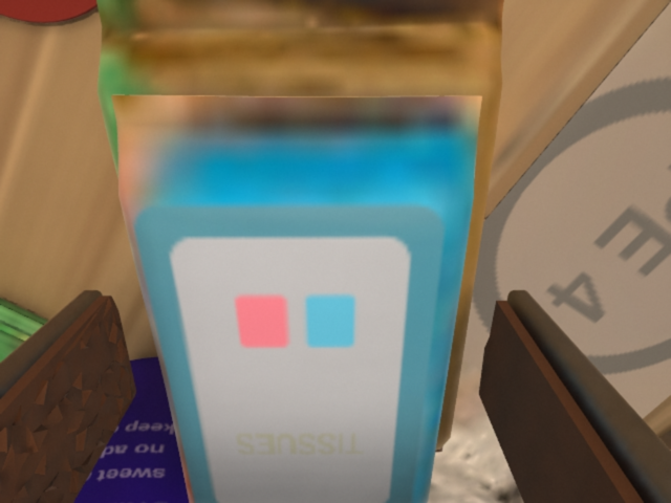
Only counting the approach direction, pixel x=642, y=77 is forward of the fingertip plane by 12 centimeters.
Only counting the approach direction, pixel x=486, y=68 is forward of the fingertip plane by 1 centimeter.
Using the gripper's own axes, the move from the fingertips to pixel x=466, y=37 is 3 centimeters right, 6 centimeters up and 2 centimeters forward.
In the gripper's frame, pixel x=642, y=77 sits relative to its pointing line, up or down, at 5 centimeters up.
Relative to the end effector, pixel x=486, y=68 falls on the right.
With respect to the fingers, pixel x=642, y=77 is located on the right.
